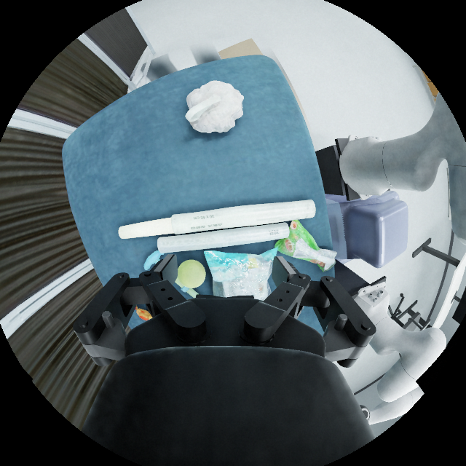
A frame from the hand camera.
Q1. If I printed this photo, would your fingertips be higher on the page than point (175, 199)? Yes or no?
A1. no

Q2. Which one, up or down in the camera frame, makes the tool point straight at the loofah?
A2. up

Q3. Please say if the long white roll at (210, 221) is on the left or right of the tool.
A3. left

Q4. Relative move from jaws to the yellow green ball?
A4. left by 7 cm / down by 12 cm / forward by 18 cm

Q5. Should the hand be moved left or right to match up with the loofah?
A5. left

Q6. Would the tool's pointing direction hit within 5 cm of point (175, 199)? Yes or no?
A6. no

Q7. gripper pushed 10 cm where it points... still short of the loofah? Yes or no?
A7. yes

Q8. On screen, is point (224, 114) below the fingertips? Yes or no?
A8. no

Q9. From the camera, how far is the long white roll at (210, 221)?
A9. 36 cm

